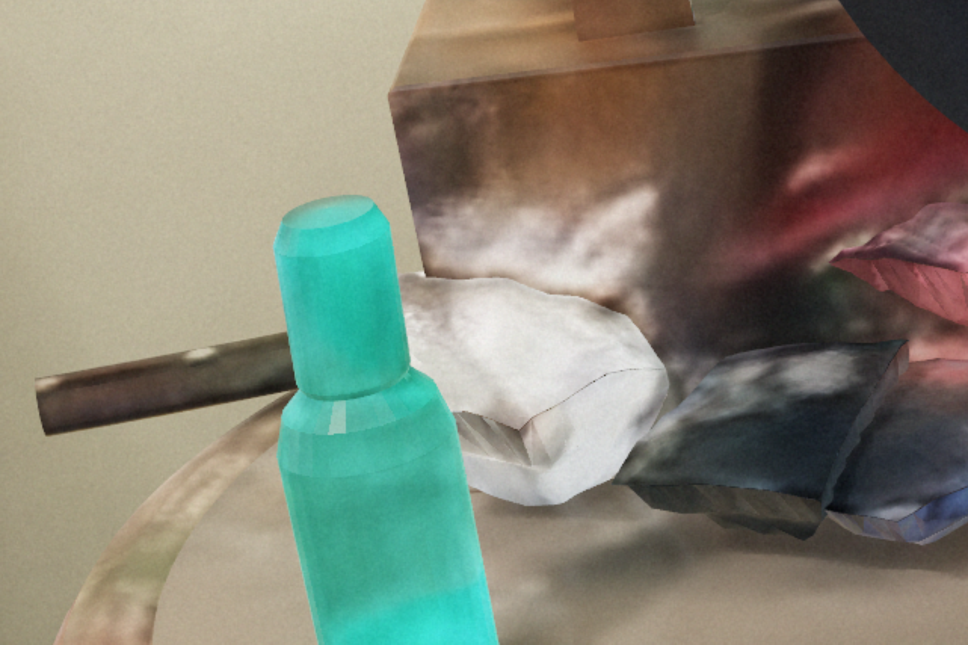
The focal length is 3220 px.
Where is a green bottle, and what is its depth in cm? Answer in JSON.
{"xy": [394, 484], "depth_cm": 76.8}
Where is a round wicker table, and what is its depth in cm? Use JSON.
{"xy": [121, 597], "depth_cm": 88.5}
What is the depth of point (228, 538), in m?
0.915
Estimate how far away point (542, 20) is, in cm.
91.2
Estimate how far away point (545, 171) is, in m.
0.877
